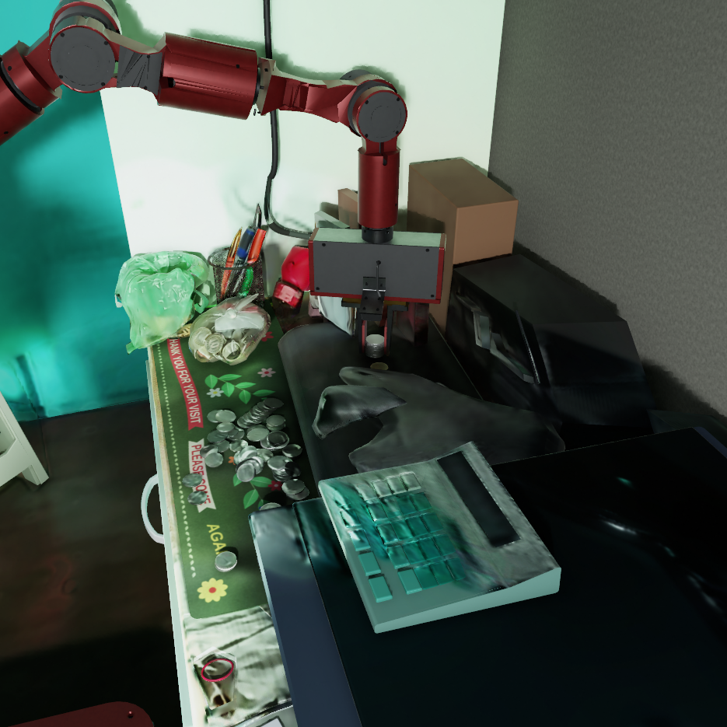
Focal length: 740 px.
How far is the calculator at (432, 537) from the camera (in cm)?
49.3
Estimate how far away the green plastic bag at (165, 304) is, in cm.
111.4
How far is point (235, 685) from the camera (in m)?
0.61
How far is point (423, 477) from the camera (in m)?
0.55
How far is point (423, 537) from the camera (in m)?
0.49
